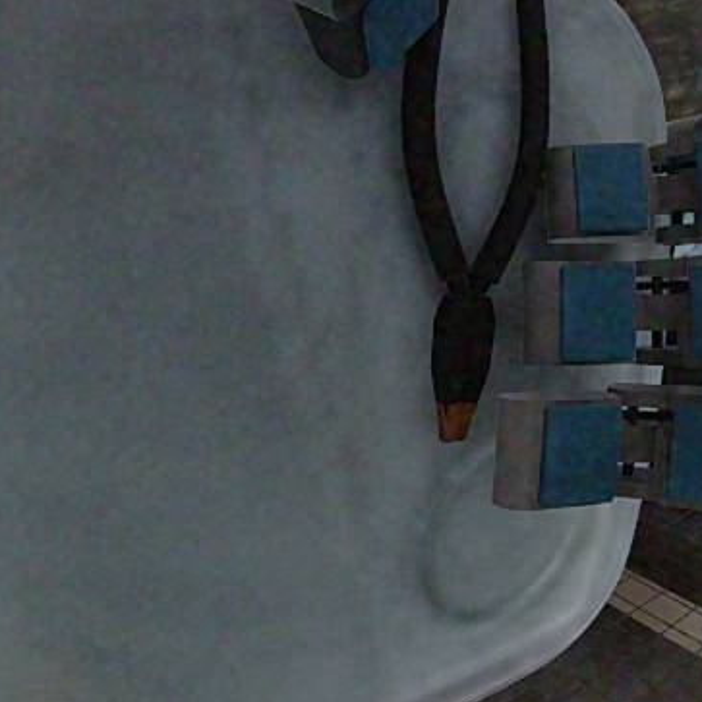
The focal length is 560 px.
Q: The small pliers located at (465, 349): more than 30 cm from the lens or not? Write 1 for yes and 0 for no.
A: 0
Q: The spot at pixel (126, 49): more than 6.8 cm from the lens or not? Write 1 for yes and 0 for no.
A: 1
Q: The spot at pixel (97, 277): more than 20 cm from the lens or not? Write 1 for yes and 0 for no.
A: 0
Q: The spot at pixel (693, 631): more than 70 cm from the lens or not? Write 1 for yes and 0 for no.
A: 1
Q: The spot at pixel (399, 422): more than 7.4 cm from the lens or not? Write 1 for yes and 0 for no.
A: 1
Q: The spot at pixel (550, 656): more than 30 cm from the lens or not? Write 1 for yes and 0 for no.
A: 0
